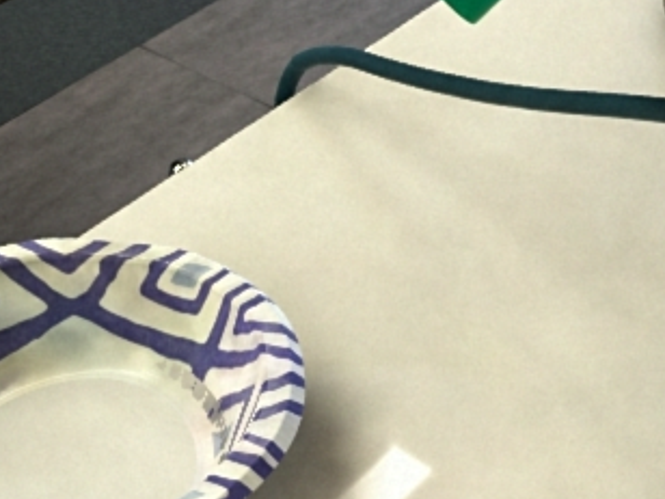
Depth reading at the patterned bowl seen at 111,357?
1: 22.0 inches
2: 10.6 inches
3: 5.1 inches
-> 1
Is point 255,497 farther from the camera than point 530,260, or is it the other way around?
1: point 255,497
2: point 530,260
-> 2
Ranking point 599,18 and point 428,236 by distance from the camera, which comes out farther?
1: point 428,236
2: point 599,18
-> 2
